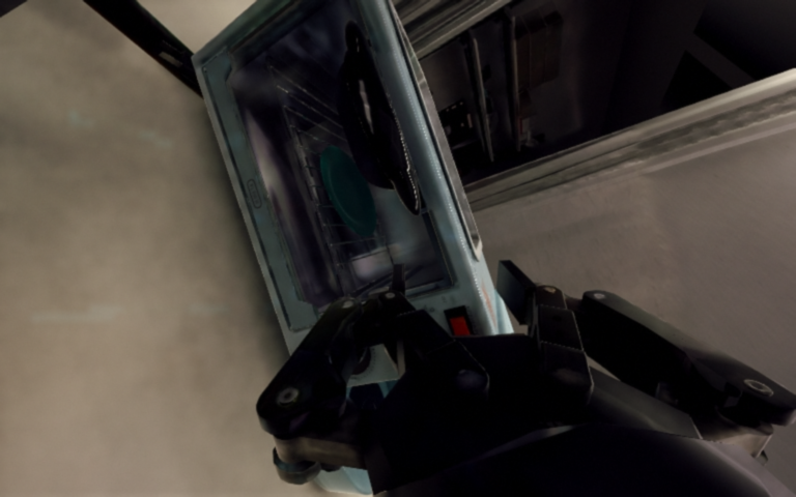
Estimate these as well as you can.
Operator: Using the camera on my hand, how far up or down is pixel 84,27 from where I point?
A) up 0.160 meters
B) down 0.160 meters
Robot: A
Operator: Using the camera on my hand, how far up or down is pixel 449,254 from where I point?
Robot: Up 0.007 meters
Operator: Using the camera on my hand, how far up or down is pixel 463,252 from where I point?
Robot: Up 0.010 meters
